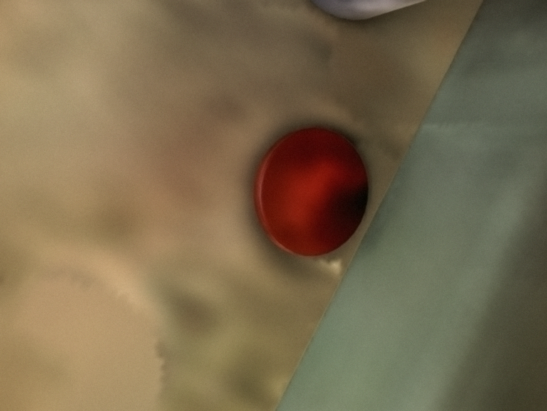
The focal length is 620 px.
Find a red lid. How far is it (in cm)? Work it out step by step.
Position in the image: (305, 167)
Edges: (311, 127), (311, 256)
Span in the image = 256 − 127 = 129 px
Physical span ≈ 7.3 cm
Distance = focal length × physical span ÷ span in the image = 620 × 7.3 ÷ 129 = 35.1 cm
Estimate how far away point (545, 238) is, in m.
0.272
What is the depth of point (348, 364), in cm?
33.1
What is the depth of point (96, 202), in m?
0.303
